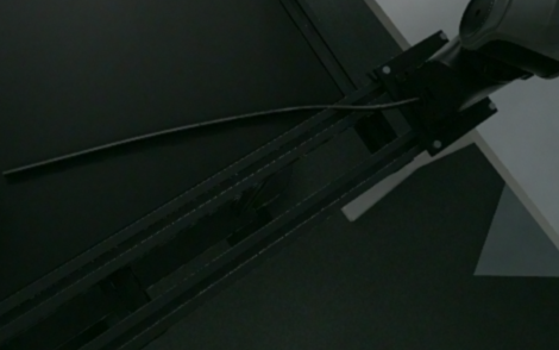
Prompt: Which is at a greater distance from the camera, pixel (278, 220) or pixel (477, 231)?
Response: pixel (477, 231)

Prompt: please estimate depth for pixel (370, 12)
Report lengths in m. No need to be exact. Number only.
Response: 1.5

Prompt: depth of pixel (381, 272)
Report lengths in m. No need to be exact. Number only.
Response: 1.3

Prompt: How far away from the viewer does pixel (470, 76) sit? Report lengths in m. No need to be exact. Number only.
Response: 0.4

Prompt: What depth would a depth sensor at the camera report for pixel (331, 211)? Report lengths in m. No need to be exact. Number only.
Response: 0.5

